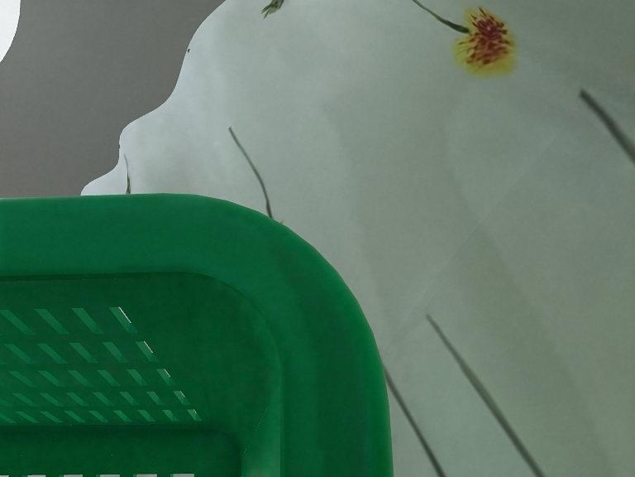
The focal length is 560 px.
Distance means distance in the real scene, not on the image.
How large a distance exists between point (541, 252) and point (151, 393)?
195 mm

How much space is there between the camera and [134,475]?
175 millimetres

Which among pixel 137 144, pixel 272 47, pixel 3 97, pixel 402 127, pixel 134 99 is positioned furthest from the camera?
pixel 134 99

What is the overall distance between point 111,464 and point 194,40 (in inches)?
25.02

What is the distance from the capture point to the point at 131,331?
117 millimetres

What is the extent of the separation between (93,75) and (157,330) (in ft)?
6.228

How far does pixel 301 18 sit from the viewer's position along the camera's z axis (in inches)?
21.71

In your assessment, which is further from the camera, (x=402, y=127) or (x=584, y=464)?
(x=402, y=127)

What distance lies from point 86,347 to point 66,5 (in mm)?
1836

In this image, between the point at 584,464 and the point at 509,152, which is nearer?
the point at 584,464

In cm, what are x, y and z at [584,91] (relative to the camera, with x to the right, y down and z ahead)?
(13.0, -7.1, 27.0)

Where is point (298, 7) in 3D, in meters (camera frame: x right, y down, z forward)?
(-0.019, -0.235, 0.566)

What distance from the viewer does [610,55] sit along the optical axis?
0.235 meters

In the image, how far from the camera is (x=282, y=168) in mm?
477

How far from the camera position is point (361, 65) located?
17.15 inches

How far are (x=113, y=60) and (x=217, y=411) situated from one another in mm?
1858

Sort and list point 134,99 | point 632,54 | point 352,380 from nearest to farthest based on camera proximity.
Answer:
point 352,380
point 632,54
point 134,99

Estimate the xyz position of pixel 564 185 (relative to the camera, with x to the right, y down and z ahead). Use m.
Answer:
(0.120, -0.026, 0.271)

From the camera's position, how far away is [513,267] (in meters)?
0.277

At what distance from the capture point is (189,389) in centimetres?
14.8

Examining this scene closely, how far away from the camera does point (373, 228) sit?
37.1cm

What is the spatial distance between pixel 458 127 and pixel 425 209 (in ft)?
0.175

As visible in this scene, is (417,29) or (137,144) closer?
(417,29)
